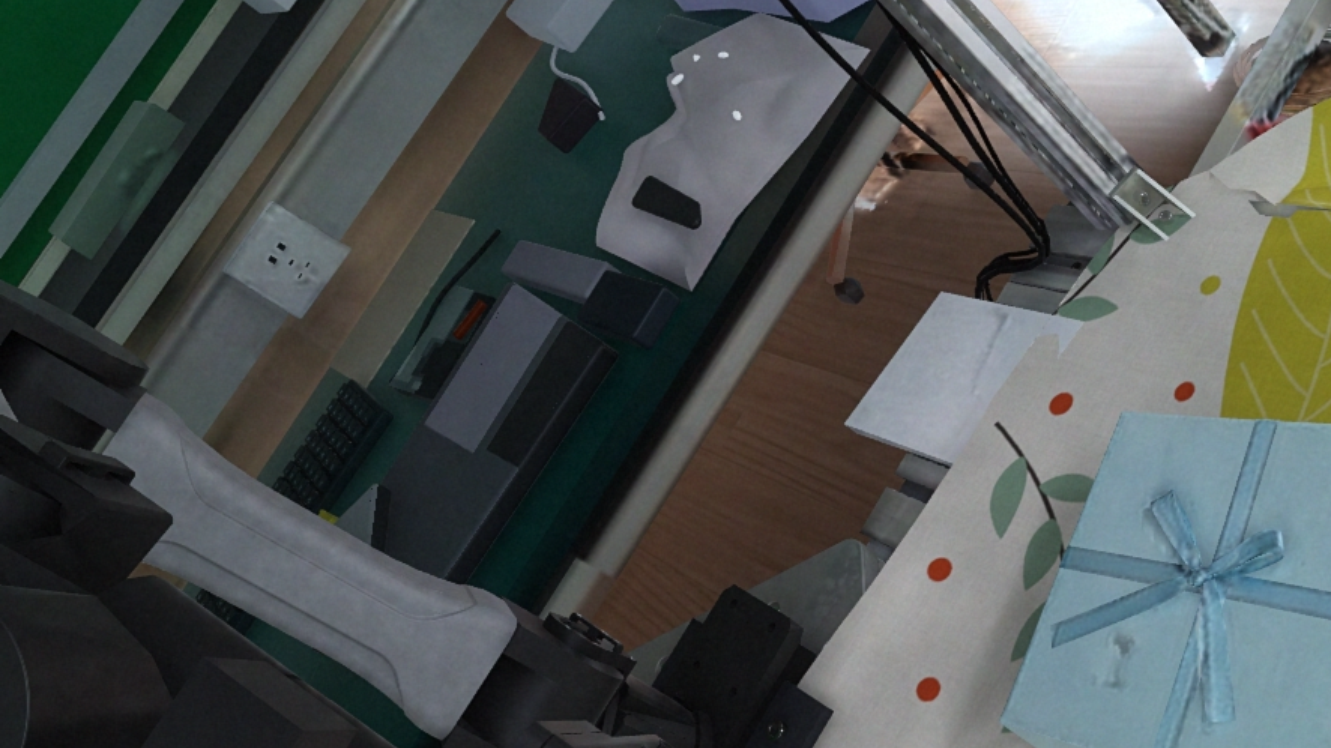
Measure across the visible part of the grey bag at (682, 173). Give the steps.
Physical size ≈ 23.7 cm
Endpoints: (620, 256), (794, 24)
Apparent size = √((794 - 620)² + (256 - 24)²) = 290 px
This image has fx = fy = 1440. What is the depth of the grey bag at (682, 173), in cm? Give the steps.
Depth = focal length · physical size / apparent size = 1440 · 23.7 / 290 = 117.7 cm
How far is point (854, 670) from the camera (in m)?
0.751
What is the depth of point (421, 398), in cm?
133.0
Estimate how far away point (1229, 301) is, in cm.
72.8
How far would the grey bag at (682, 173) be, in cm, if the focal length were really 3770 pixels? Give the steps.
Depth = focal length · physical size / apparent size = 3770 · 23.7 / 290 = 308.1 cm
